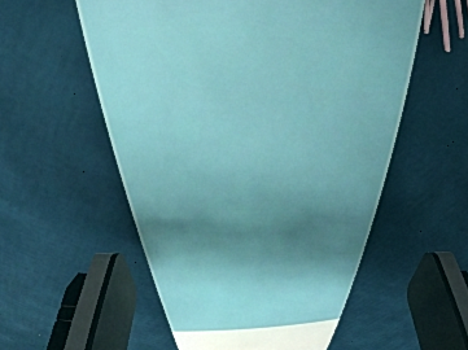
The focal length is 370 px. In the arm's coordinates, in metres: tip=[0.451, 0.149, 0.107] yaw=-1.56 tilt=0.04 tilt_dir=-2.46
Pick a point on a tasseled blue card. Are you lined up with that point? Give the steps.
Tasseled blue card: at (183, 3)
Going straight down, the gripper lands at: (273, 239)
Offset right in the image ≈ -0.019 m
Offset up in the image ≈ 0.066 m
Image right, in the arm's axes = (cos(yaw), sin(yaw)) = (cos(-1.56), sin(-1.56)) = (0.011, -1.000)
Image up, in the arm's axes = (-sin(yaw), cos(yaw)) = (1.000, 0.011)
Move = offset right · image right + offset up · image up = -0.019 · (0.011, -1.000) + 0.066 · (1.000, 0.011) = (0.066, 0.020) m
Goal = tip + move = (0.451, 0.149) + (0.066, 0.020) = (0.517, 0.169) m
Length of the move = √(0.066² + 0.020²) = 0.069 m
Lined up (within 0.02 m)? 0.069 ≥ 0.02, so no
